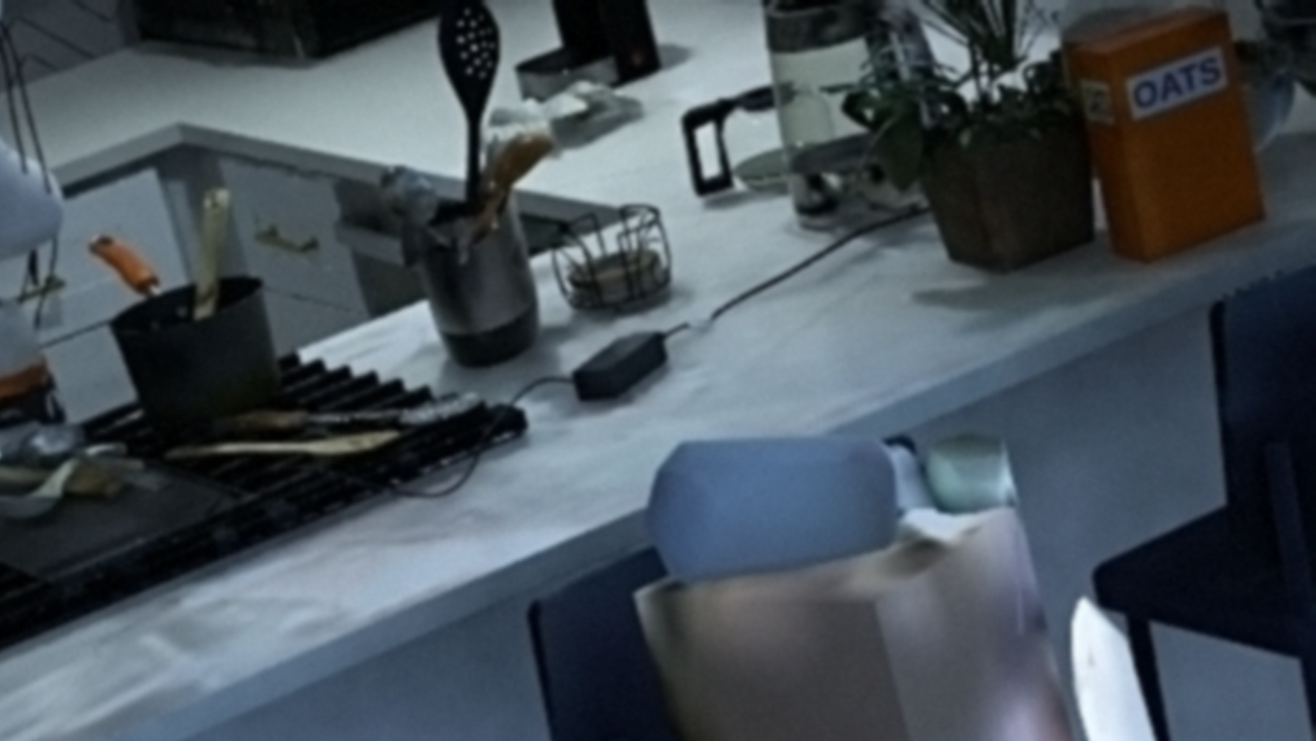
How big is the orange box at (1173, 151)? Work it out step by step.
Actual size ≈ 22.5 cm
Endpoints: (1147, 20), (1192, 246)
Size in the image = √((1192 - 1147)² + (246 - 20)²) = 230 px
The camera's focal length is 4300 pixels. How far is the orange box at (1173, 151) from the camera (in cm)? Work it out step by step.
Depth = focal length × actual size / size in the image = 4300 × 22.5 / 230 = 420.7 cm
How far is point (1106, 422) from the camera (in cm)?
438.1
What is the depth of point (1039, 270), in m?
4.31
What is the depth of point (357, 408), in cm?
441.5
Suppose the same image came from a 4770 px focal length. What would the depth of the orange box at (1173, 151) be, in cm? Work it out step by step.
Depth = focal length × actual size / size in the image = 4770 × 22.5 / 230 = 466.6 cm
